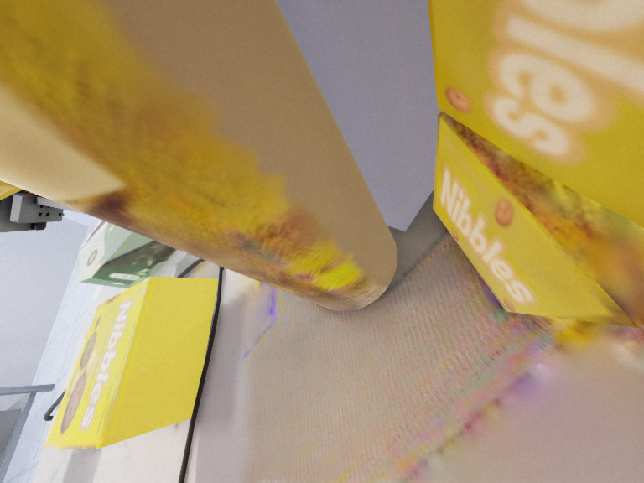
Is the yellow snack box at 150,356 in excess of 260 millimeters from the lens?
Answer: No
If you measured from the camera, would the point at 412,71 or the black glue gun cord at 217,304 be closer?
Answer: point at 412,71
closer one? the point at 199,282 / the point at 376,137
Answer: point at 376,137
Checking: how far is the point at 402,228 from my camera right now, in millimeters? Number only.
Answer: 161
Where along the depth axis is the point at 26,225, counting from the camera, in millimeters? Number only.
Answer: 207
Is the point at 432,72 out past 170 millimeters from the camera?
Answer: No
I'm wondering how far the yellow snack box at 150,356 is from the black glue gun cord at 217,304. [millimeters] Number only.
Answer: 64
